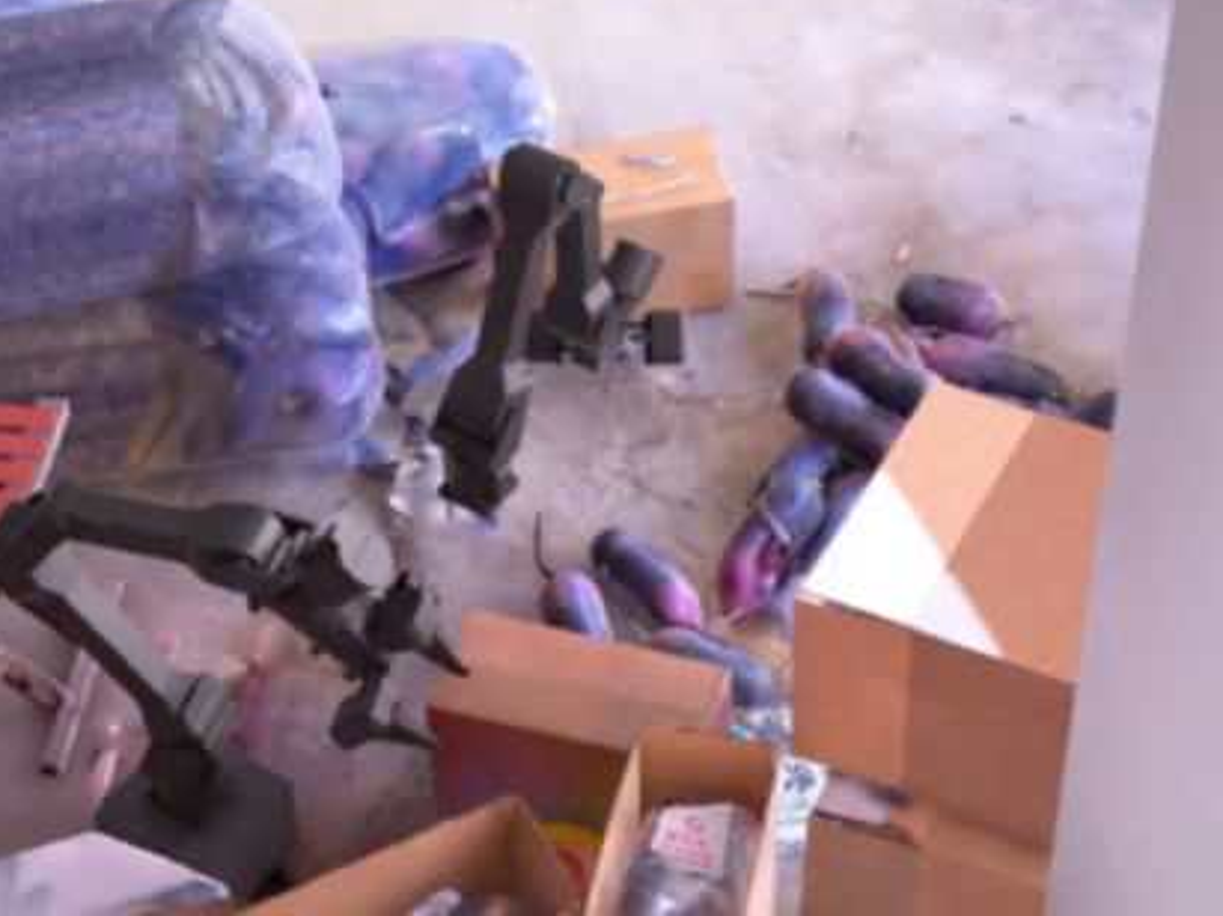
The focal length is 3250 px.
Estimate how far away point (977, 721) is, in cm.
271.5
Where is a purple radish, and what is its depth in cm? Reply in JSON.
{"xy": [745, 590], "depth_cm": 346.3}
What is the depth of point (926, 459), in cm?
281.6
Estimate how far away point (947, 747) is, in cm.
275.2
